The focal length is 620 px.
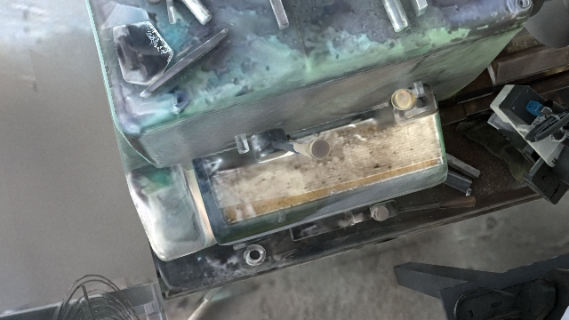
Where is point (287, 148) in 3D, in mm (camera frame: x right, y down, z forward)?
(3, -11, 614)

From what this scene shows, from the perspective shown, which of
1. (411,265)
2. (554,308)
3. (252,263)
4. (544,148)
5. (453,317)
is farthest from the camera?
(411,265)

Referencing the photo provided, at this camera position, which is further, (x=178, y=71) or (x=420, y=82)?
(x=420, y=82)

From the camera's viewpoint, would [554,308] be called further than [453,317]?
No

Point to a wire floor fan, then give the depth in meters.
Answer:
(93, 275), 1.108 meters

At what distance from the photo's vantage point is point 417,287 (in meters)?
1.445

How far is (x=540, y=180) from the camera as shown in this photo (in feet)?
2.159

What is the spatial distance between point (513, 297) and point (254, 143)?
407 mm

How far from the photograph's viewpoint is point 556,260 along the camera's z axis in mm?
820

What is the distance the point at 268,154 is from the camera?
658mm

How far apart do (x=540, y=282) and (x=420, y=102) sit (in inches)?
9.83

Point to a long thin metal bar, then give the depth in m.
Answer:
(151, 88), 0.524 m

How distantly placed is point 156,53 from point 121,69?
0.033 metres

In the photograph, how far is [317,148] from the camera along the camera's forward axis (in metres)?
0.555

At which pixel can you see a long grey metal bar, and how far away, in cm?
(392,12), 52.2 cm

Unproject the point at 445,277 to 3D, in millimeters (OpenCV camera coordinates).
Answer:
(296, 216, 1139)

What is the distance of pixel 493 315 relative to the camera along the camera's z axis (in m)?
0.790

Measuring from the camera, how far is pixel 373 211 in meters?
0.782

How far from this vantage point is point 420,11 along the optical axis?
52.6 cm

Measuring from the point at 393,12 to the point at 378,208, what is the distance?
0.319 meters
